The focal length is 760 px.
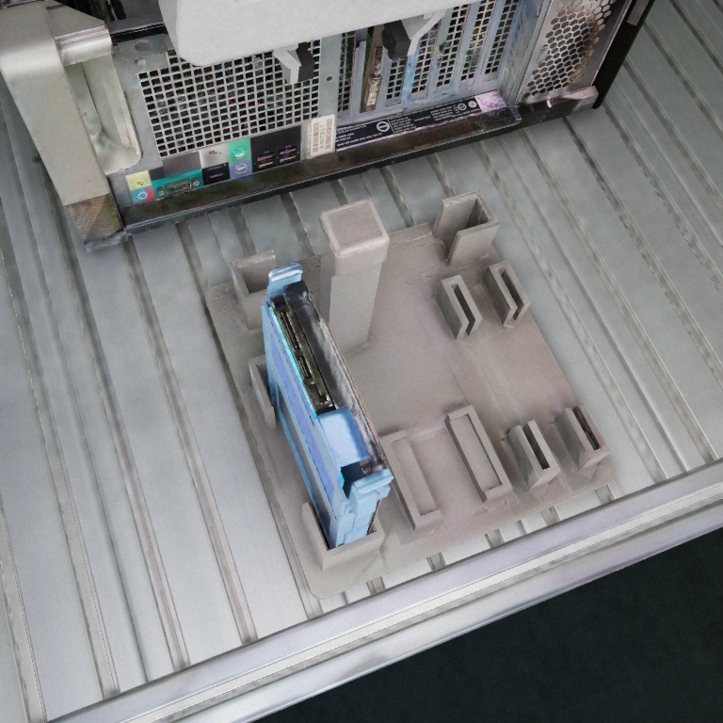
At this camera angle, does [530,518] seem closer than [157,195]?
Yes

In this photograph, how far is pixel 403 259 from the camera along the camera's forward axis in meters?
0.544

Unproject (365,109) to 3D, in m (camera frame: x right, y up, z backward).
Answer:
(0.003, 0.187, -0.565)

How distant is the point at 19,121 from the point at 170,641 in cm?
39.8

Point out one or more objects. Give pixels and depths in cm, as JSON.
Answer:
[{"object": "hard drive", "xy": [340, 483], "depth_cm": 33.3}]

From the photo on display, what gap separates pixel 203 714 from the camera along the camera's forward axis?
16.64 inches

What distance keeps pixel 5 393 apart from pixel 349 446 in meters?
0.277

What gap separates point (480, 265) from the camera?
21.51 inches

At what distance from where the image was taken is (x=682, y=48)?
0.663 m

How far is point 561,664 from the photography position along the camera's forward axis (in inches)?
48.78

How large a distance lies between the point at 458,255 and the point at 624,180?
16.8 cm

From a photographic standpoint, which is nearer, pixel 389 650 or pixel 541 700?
pixel 389 650

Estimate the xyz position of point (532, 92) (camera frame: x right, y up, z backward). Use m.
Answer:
(0.133, 0.210, -0.595)

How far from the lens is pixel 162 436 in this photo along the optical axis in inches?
19.13

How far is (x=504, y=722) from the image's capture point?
3.927ft

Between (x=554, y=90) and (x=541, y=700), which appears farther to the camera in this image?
(x=541, y=700)

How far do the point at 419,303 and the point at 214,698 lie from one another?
280mm

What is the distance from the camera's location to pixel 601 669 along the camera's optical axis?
48.83 inches
